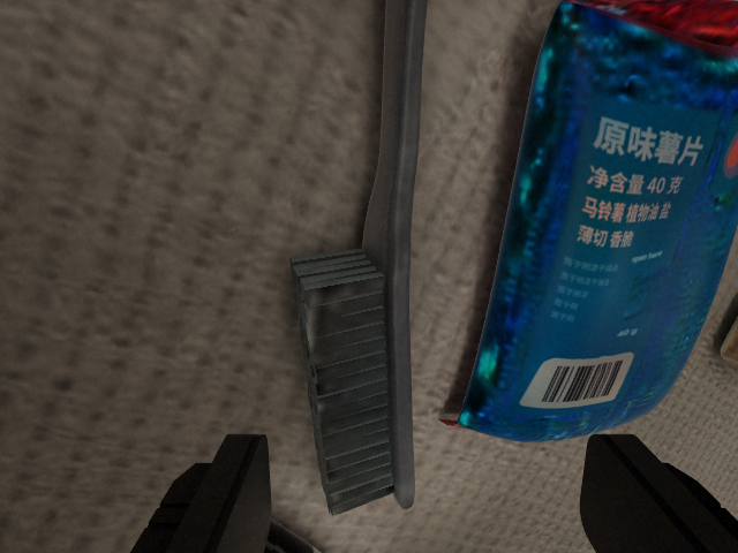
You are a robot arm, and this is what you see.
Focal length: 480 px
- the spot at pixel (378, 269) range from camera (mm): 135
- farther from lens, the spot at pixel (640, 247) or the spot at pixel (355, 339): spot at pixel (640, 247)
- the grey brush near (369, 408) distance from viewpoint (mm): 149
